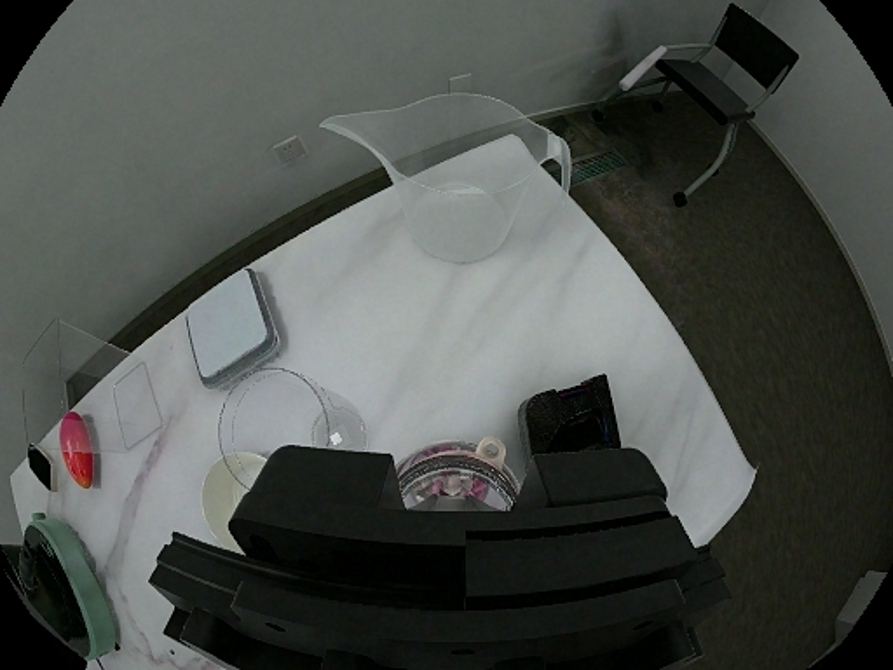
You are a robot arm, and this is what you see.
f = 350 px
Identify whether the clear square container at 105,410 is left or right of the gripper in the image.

left

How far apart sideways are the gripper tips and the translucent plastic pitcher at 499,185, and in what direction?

6.0 cm to the right

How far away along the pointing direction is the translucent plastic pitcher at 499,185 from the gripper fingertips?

33.7 cm

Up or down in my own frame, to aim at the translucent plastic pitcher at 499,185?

up

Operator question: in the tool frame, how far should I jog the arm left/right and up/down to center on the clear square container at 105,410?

36.5 cm to the left and 3.6 cm down

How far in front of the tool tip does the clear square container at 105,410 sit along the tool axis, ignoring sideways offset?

7.1 cm

